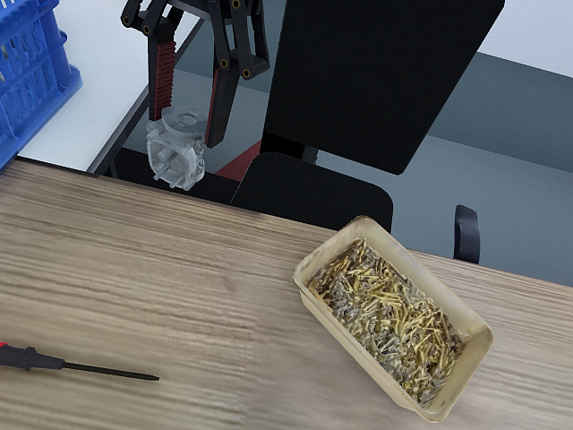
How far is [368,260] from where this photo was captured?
409 millimetres

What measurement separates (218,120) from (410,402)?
11.06 inches

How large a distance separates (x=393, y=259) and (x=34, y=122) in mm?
458

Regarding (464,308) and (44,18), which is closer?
(464,308)

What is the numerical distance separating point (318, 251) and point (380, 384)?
0.446ft

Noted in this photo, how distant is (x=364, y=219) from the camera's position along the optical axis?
1.353 ft

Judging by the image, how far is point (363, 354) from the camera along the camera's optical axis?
31.7 centimetres

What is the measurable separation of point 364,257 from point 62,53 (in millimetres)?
465

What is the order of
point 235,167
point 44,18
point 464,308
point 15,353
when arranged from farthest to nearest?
point 235,167
point 44,18
point 464,308
point 15,353

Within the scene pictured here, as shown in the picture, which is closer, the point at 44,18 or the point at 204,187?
the point at 44,18

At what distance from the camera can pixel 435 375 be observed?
0.336m

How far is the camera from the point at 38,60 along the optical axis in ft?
1.459

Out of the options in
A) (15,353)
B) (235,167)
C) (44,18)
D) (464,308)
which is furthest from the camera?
(235,167)

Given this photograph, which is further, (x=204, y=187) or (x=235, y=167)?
(x=235, y=167)

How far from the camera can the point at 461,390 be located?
31.2cm

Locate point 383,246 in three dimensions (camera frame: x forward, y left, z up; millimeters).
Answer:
(410, -107, -35)

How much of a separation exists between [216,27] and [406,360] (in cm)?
33.9

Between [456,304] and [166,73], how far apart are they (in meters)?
0.349

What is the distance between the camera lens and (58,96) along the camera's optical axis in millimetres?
492

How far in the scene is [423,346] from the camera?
0.356m

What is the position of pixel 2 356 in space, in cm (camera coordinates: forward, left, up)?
(29.2, 22.2, -11.0)

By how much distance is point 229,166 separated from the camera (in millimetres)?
1493

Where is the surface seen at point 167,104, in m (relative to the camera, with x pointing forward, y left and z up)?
(0.354, 0.112, 0.105)
